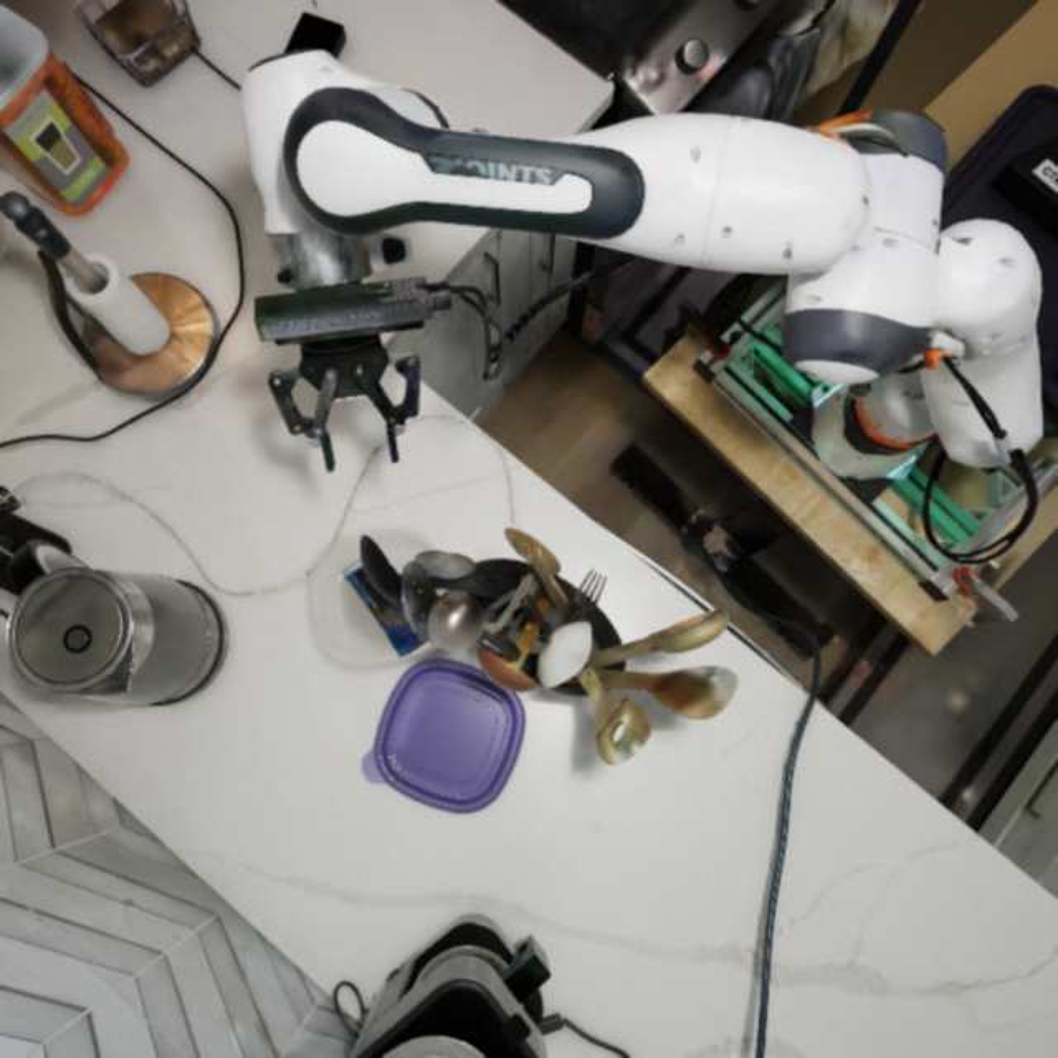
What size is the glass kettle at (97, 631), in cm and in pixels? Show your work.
Physical size ≈ 23.1 cm
Edges: (13, 607), (211, 664)
Size in pixels = sqrt((211 - 13)^2 + (664 - 607)^2) = 206 px
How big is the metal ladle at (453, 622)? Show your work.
Physical size ≈ 6.1 cm
Edges: (429, 642), (479, 602)
Size in pixels = sqrt((479 - 429)^2 + (642 - 602)^2) = 64 px
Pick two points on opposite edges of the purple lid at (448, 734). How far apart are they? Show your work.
Physical size ≈ 17.4 cm
Edges: (383, 708), (515, 762)
Size in pixels = sqrt((515 - 383)^2 + (762 - 708)^2) = 143 px
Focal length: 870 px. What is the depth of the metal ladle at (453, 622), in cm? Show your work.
Distance from the camera = focal length * physical size / size in pixels = 870 * 6.1 / 64 = 82.9 cm
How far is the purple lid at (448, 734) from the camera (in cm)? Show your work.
Distance from the camera = focal length * physical size / size in pixels = 870 * 17.4 / 143 = 105.9 cm
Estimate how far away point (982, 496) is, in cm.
131.8
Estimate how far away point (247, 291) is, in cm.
116.3
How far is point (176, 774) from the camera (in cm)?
105.0
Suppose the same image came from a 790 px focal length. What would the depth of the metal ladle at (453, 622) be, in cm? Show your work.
Distance from the camera = focal length * physical size / size in pixels = 790 * 6.1 / 64 = 75.3 cm
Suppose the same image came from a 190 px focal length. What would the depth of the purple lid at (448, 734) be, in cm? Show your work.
Distance from the camera = focal length * physical size / size in pixels = 190 * 17.4 / 143 = 23.1 cm
